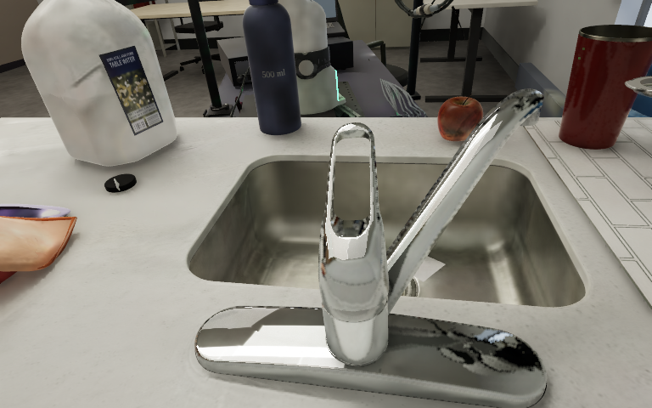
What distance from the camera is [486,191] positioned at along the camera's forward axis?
0.573m

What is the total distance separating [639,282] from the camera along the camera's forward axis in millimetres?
325

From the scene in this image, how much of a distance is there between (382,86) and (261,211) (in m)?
0.746

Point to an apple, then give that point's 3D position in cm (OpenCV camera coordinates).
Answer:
[453,112], at (18.2, -13.0, 55.6)

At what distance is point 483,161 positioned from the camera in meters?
0.281

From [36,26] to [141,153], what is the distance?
196 mm

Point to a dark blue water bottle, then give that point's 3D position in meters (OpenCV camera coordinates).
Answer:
(278, 77), at (-0.072, -0.192, 0.596)

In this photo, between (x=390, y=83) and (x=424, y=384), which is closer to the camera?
(x=424, y=384)

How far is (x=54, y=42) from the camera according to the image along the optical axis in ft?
1.597

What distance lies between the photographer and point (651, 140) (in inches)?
21.05

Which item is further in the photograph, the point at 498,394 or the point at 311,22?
the point at 311,22

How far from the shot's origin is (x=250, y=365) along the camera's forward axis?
0.275 m

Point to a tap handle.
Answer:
(364, 252)

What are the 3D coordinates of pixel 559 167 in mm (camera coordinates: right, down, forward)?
(294, -47, 492)

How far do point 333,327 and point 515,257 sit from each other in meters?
0.401

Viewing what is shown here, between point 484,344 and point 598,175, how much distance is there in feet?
1.045

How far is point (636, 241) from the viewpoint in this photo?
36.7 cm

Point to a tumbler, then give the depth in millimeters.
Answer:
[592, 97], 490 millimeters

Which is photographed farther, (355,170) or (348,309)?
(355,170)

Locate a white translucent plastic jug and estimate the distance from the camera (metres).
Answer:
(87, 56), 0.498 metres

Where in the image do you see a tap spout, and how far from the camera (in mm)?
(461, 184), 279 mm

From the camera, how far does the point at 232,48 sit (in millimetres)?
1396

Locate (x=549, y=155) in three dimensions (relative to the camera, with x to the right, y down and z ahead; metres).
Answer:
(0.297, -0.064, 0.518)
